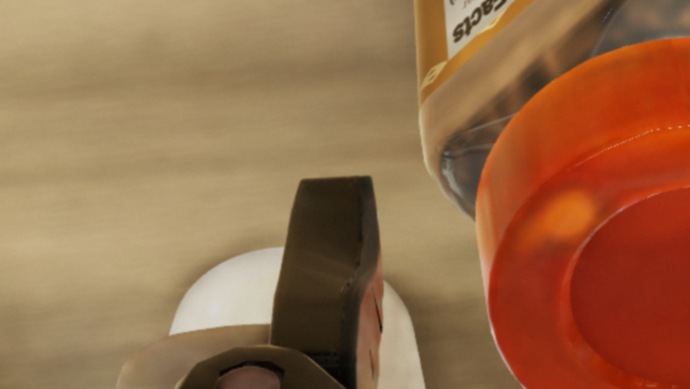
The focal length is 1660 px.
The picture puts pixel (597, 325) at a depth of 17.5cm.
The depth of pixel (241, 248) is 30.2cm.
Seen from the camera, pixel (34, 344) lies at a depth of 31.6cm.
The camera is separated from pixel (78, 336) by 31.4cm.
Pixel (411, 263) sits 30.3cm from the camera.
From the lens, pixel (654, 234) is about 16.8cm away.
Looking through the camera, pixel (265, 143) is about 28.8cm away.
